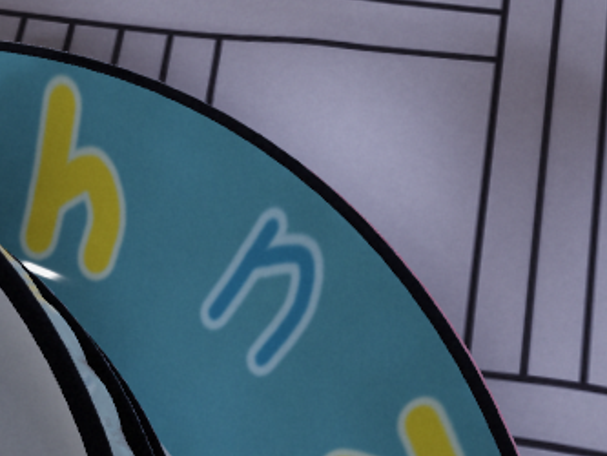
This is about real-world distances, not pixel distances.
Q: dist the spot at pixel column 102, row 389 to the spot at pixel column 361, row 453?
A: roughly 75 mm
Q: dist the spot at pixel column 221, row 148 to the spot at pixel column 336, row 303?
A: roughly 29 mm
Q: dist the spot at pixel column 223, row 205 to the spot at pixel column 414, row 305?
A: roughly 35 mm
